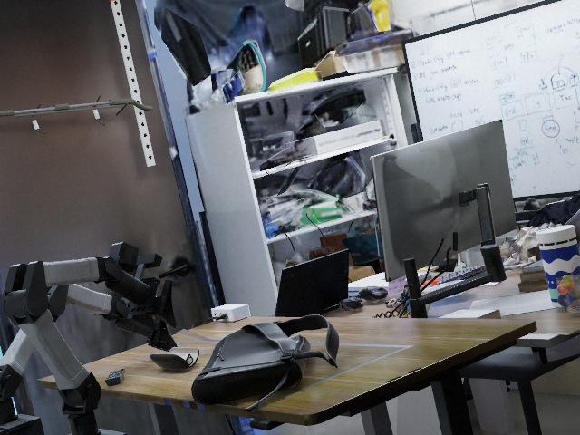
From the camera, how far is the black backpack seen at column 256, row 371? It's roughly 2.70 m from the lens.
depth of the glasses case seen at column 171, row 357 It's roughly 3.23 m from the lens.
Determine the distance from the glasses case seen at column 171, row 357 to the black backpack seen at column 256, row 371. Estimated: 0.59 m.
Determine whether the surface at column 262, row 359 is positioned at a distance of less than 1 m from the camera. No
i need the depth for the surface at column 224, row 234 Approximately 5.28 m.
